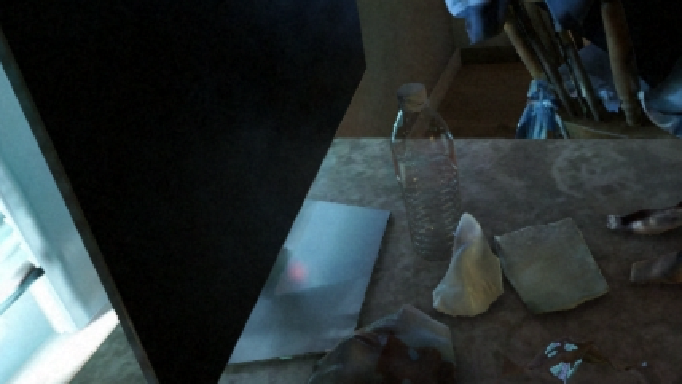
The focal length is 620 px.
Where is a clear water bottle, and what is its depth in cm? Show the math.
Position in the image: (431, 179)
Edge pixels: (401, 189), (458, 179)
Size in pixels = √((458 − 401)² + (189 − 179)²) = 58 px
True size ≈ 5.8 cm
Depth = focal length × true size ÷ size in pixels = 620 × 5.8 ÷ 58 = 62.0 cm
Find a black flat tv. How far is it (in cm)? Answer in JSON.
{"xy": [176, 42], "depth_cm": 42.5}
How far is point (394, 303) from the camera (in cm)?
63.7
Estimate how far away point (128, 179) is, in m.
0.37
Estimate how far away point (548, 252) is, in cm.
62.1
